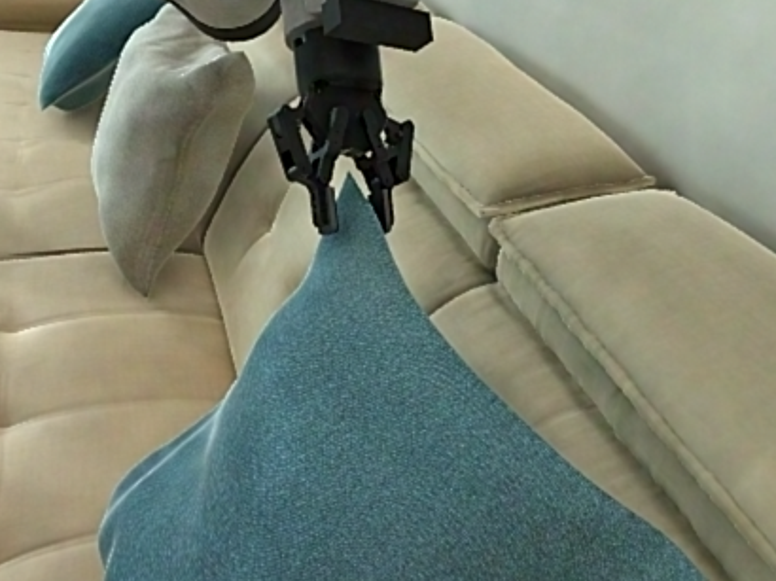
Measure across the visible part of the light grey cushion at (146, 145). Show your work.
Real size ≈ 21.5 cm
Endpoints: (98, 126), (222, 177)
Size in the image = √((222 − 98)² + (177 − 126)²) = 134 px
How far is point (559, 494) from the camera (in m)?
0.438
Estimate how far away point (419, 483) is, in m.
0.471
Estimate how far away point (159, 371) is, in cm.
102.8
